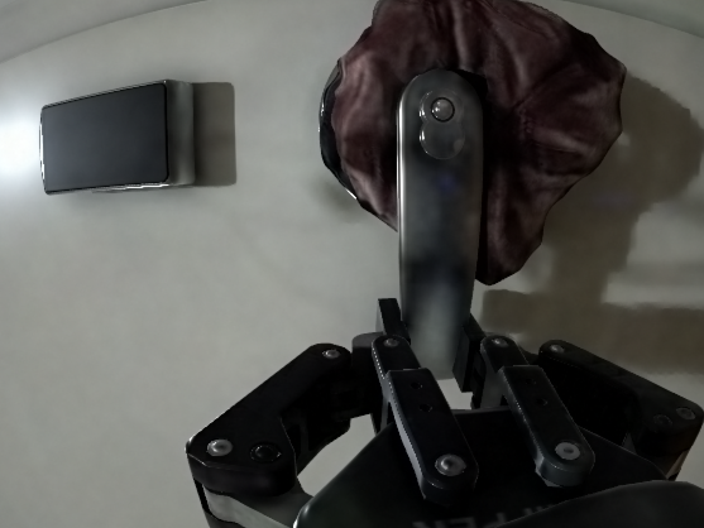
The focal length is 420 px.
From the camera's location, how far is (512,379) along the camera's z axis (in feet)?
0.321

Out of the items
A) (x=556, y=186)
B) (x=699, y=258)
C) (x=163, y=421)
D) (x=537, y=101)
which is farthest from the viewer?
(x=163, y=421)

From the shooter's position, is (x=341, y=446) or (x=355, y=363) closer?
(x=355, y=363)

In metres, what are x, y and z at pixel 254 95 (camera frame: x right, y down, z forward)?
(-0.046, -0.081, 0.187)

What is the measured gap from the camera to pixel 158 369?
0.763ft

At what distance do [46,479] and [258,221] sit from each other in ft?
1.101

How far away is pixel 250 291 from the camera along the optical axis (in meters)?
0.213

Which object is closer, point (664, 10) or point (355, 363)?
point (355, 363)

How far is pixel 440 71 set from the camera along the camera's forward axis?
4.77 inches

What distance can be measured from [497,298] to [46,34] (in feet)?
1.027

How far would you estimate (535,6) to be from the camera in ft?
0.345

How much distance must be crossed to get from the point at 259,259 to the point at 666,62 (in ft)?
0.794

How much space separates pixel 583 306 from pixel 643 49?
0.466ft

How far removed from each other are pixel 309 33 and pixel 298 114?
0.040 meters

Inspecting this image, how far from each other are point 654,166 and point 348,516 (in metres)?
0.217

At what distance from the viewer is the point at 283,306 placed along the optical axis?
0.702 ft

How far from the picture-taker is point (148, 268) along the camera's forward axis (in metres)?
0.215

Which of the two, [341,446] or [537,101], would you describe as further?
[341,446]

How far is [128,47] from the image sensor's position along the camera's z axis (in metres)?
0.184

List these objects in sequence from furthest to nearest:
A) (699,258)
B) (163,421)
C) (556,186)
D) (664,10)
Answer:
(163,421)
(699,258)
(664,10)
(556,186)

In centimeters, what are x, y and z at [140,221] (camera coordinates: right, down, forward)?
(-11.5, -2.4, 20.9)

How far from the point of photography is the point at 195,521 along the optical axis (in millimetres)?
269

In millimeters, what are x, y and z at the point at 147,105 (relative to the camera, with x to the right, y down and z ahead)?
(-95, -75, 172)
